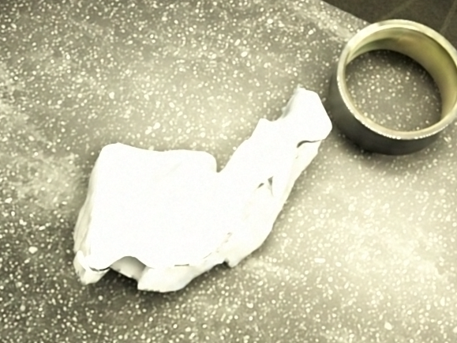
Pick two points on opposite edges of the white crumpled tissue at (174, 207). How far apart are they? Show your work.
Real size ≈ 16.0 cm
Opposite edges: (74, 239), (307, 165)
Size in the image = √((307 - 74)² + (239 - 165)²) = 244 px
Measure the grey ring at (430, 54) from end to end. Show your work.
Real size ≈ 9.3 cm
Opposite edges: (349, 138), (441, 35)
Size in the image = √((441 - 349)² + (138 - 35)²) = 138 px
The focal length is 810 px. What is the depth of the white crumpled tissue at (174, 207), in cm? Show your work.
Depth = focal length × real size / size in the image = 810 × 16.0 / 244 = 53.1 cm
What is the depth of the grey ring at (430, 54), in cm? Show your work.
Depth = focal length × real size / size in the image = 810 × 9.3 / 138 = 54.6 cm
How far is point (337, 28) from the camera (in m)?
0.601
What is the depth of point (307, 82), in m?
0.592
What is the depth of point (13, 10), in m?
0.599
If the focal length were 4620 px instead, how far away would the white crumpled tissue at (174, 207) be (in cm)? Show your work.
Depth = focal length × real size / size in the image = 4620 × 16.0 / 244 = 303.0 cm
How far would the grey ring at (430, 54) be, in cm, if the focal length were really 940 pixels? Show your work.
Depth = focal length × real size / size in the image = 940 × 9.3 / 138 = 63.3 cm
